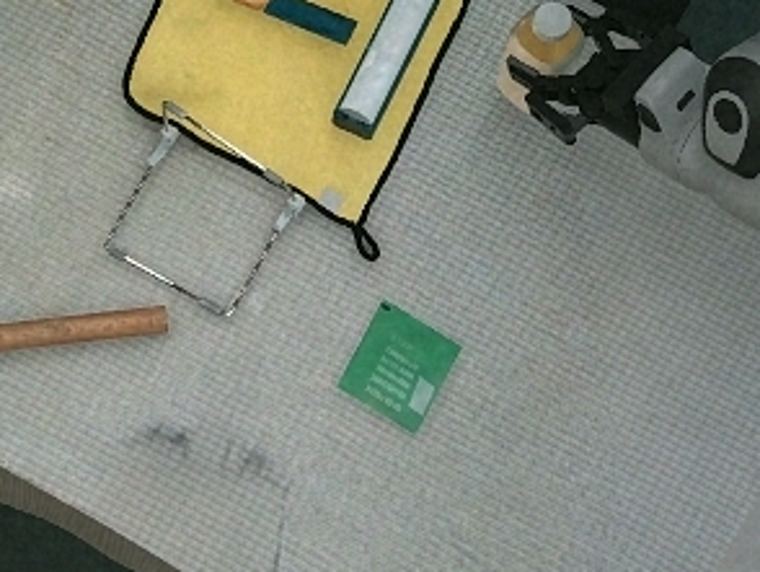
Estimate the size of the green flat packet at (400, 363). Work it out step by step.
Real span ≈ 9.8 cm
Edges: (375, 411), (422, 323)
Span in the image = √((422 − 375)² + (411 − 323)²) = 100 px
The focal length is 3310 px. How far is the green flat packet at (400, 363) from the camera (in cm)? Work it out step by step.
Depth = focal length × real span / span in the image = 3310 × 9.8 / 100 = 324.4 cm
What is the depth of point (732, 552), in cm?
314.6
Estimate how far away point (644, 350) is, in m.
3.190
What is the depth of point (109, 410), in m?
3.159
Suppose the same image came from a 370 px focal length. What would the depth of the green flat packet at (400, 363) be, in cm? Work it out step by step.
Depth = focal length × real span / span in the image = 370 × 9.8 / 100 = 36.3 cm
